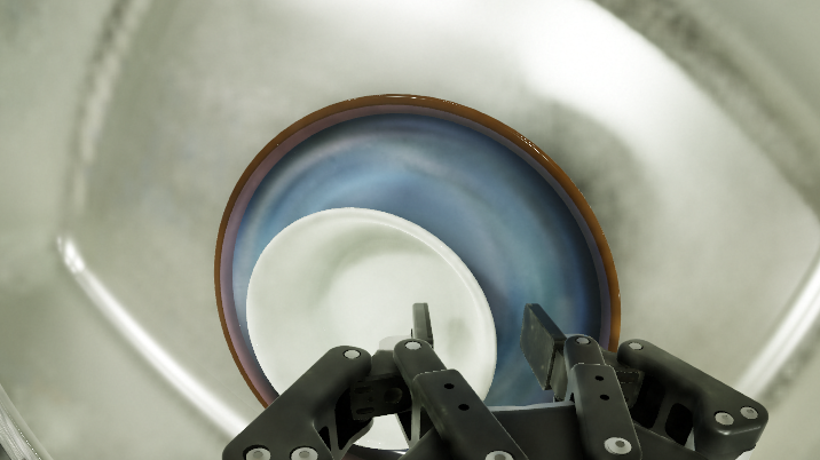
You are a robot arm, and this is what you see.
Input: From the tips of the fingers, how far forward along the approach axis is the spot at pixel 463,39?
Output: about 1.7 inches
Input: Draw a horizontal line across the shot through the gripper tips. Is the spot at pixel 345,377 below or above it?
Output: below
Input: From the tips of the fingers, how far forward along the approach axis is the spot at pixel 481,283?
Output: about 1.3 inches
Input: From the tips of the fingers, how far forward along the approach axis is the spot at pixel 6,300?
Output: about 1.3 inches
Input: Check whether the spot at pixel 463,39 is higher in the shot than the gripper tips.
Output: yes
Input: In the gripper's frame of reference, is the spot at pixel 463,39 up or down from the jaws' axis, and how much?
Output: up 5.1 inches
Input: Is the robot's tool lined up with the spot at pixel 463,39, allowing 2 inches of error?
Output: no
